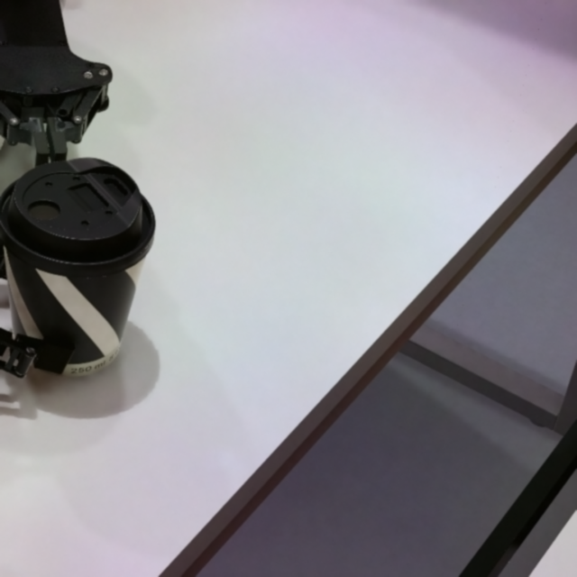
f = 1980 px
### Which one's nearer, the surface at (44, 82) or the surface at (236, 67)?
The surface at (44, 82).

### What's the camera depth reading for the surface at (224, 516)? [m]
1.098 m.

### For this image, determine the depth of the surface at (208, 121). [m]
1.351 m.

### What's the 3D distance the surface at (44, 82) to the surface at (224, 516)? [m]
0.292 m.

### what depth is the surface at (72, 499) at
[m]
1.077 m.

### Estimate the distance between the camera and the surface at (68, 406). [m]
1.129 m.

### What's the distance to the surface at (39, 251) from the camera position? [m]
1.082 m.

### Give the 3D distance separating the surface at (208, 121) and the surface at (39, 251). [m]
0.297 m.

